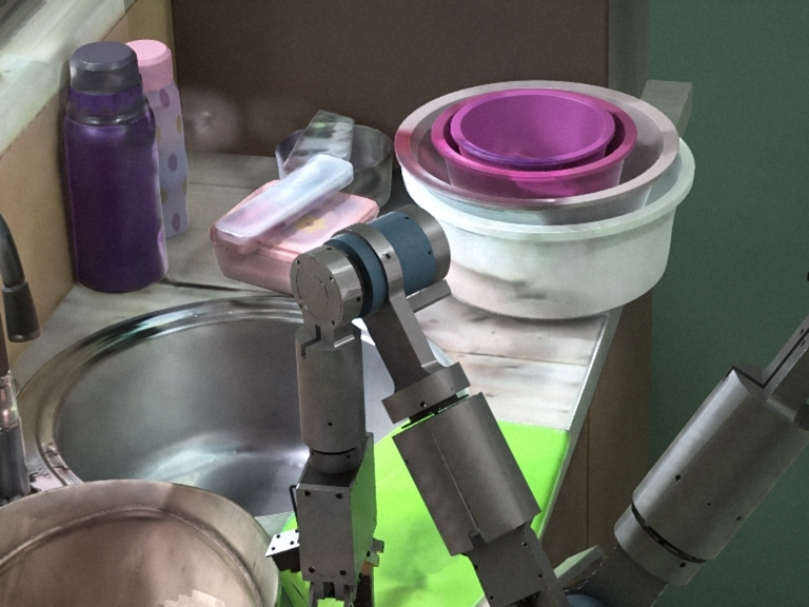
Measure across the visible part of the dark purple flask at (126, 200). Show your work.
Actual size ~ 9.4 cm
Edges: (71, 205), (161, 197)
Size in pixels = sqrt((161 - 71)**2 + (205 - 197)**2) = 90 px
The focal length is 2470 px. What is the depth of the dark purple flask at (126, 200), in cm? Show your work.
Distance from the camera = focal length * actual size / size in pixels = 2470 * 9.4 / 90 = 258.0 cm
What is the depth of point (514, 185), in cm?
250.2
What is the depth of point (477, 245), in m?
2.523
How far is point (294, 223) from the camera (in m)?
2.634
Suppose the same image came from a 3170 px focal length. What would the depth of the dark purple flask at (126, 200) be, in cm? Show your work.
Distance from the camera = focal length * actual size / size in pixels = 3170 * 9.4 / 90 = 331.1 cm
